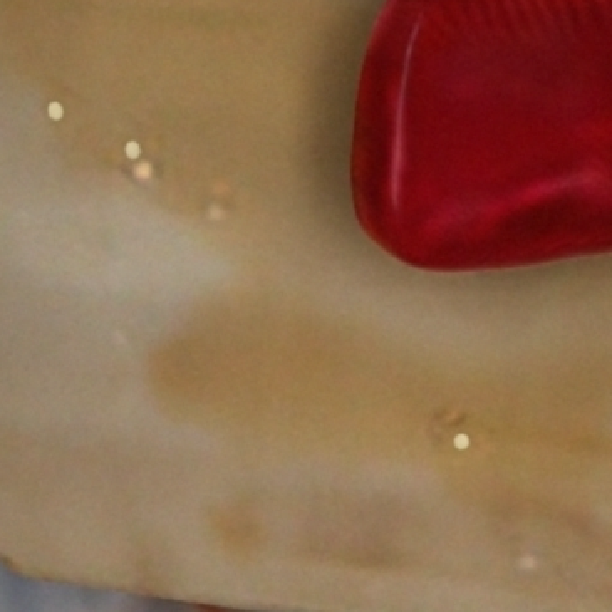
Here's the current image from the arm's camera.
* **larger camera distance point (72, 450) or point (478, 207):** Point (72, 450).
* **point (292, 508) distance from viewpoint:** 10 in.
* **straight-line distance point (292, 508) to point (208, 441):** 1 in.
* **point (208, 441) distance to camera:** 10 in.
